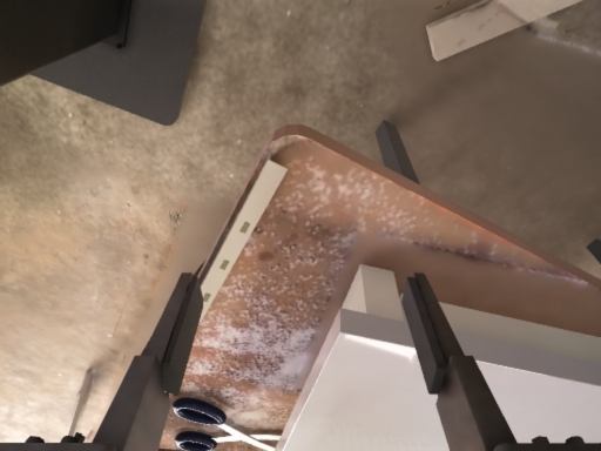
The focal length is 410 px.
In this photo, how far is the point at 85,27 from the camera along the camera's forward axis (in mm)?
746

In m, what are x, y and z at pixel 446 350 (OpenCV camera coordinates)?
(0.046, 0.039, 0.127)

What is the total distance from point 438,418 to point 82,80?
3.420 ft

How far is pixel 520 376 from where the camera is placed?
228mm

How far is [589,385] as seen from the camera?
0.751ft

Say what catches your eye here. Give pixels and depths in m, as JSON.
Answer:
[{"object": "off-white trim strip", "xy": [217, 273], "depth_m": 0.293}, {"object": "blue handled scissors", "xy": [208, 444], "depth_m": 0.428}]

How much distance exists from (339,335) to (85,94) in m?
1.01

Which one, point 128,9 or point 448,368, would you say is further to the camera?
point 128,9

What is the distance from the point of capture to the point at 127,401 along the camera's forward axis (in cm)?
10.7

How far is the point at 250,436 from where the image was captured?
0.42m

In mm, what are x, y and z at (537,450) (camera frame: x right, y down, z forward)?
(52, 50, 90)

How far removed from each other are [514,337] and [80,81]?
105.3 cm

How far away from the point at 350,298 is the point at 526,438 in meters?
0.15

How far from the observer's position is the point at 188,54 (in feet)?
3.03

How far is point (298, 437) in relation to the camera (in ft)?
0.95

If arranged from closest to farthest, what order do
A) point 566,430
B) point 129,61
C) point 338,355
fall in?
point 338,355, point 566,430, point 129,61

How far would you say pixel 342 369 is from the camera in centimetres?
23.4

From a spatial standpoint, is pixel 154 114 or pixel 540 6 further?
pixel 154 114
